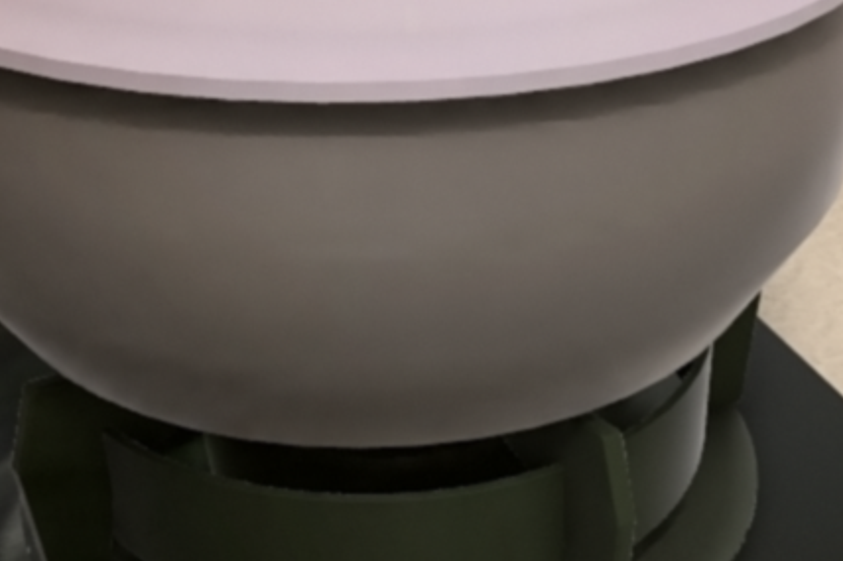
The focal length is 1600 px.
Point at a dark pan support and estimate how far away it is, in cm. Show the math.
Position in the image: (266, 552)
Opposite edges: (37, 549), (695, 474)
Span in the image = √((695 − 37)² + (549 − 474)²) = 662 px
Real span ≈ 18.3 cm
Depth = focal length × real span ÷ span in the image = 1600 × 18.3 ÷ 662 = 44.2 cm
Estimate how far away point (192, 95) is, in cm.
30.3
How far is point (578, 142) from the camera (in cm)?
32.5
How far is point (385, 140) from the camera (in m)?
0.315
